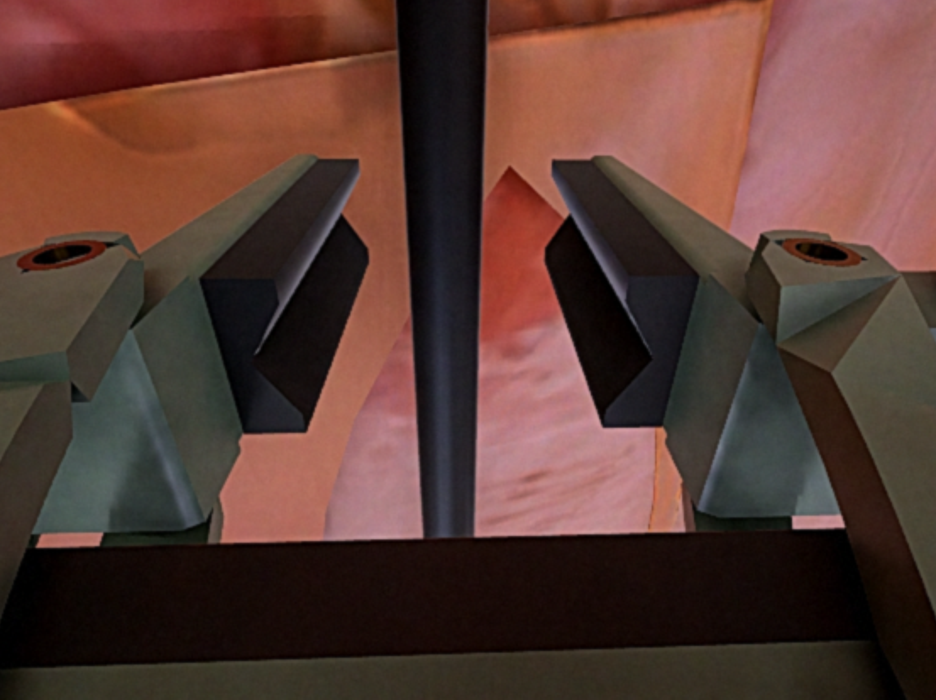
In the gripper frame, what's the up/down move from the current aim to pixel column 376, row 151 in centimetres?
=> 0.7 cm up
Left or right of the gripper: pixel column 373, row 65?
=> Left
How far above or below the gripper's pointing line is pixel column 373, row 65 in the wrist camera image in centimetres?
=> 2.5 cm up
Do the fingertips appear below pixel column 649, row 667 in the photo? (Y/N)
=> N
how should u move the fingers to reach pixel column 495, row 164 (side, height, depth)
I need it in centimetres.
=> 0.9 cm right; 0.2 cm up; 2.8 cm forward
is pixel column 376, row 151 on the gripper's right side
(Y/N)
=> N
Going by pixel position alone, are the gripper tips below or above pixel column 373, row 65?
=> Below
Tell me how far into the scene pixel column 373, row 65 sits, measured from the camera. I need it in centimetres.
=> Around 10.6 cm
